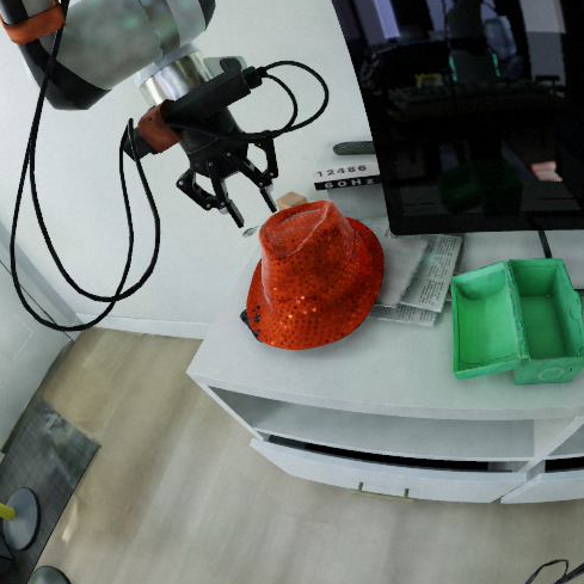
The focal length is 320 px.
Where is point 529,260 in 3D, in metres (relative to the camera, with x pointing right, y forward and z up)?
(0.288, 0.313, 0.033)

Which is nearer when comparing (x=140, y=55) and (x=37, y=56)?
(x=37, y=56)

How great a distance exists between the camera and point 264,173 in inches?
15.12

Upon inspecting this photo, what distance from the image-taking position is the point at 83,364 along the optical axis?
1.537 metres

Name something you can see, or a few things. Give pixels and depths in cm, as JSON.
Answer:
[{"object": "yellow barrier post", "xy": [16, 514], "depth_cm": 81.1}, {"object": "rectangular box", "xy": [326, 177], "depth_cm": 53.0}, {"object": "green container", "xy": [551, 329], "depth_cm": 30.1}, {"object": "orange hat", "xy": [305, 246], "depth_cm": 37.6}]

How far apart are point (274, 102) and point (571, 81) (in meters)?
0.532

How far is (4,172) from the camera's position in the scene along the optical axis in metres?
0.941

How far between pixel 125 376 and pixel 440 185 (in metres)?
1.505

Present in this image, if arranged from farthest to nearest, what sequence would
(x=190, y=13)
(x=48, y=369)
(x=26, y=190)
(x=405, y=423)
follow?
1. (x=48, y=369)
2. (x=26, y=190)
3. (x=405, y=423)
4. (x=190, y=13)

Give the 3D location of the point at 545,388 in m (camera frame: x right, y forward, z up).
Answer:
(0.276, 0.263, -0.109)

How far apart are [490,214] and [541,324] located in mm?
168

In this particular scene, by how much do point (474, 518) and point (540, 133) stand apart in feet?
2.792

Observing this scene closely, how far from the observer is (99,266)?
1.233m

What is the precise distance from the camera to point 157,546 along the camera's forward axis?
2.461 ft

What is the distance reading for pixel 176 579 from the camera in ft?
2.153

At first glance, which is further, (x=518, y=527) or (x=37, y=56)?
(x=518, y=527)

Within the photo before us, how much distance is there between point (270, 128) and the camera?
24.30 inches

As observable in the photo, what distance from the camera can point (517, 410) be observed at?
0.874ft
